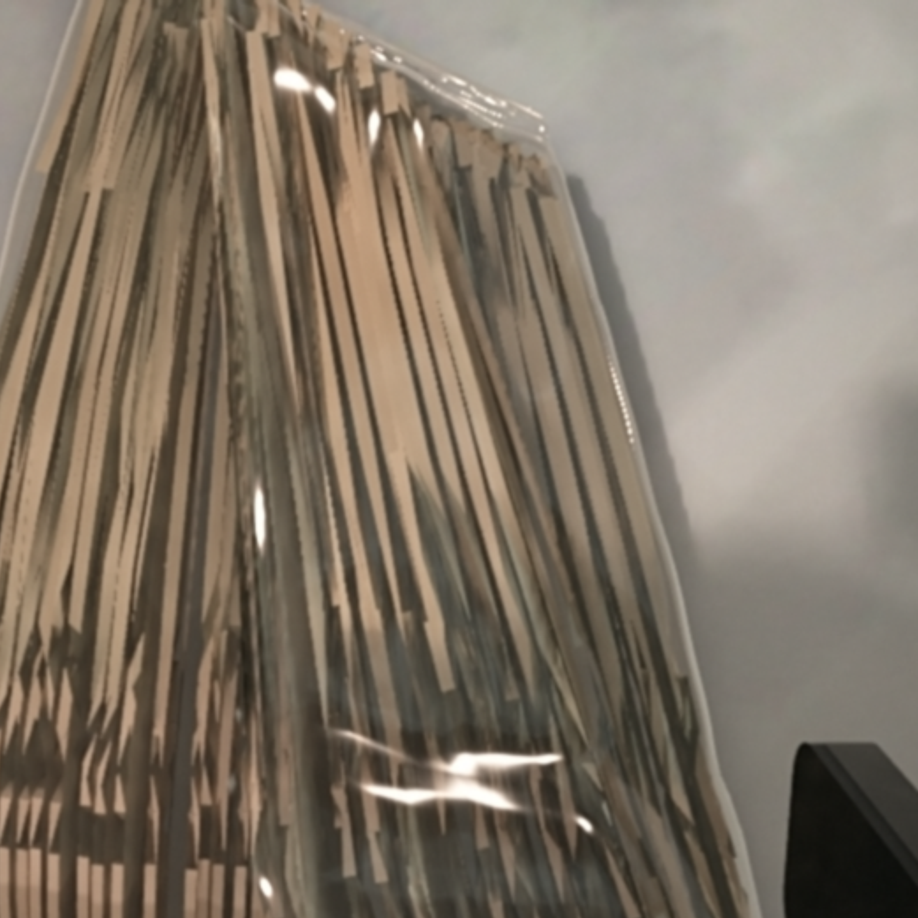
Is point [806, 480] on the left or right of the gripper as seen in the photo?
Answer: right
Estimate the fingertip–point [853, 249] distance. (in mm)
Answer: 187 mm
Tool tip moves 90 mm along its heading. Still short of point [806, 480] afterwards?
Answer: yes
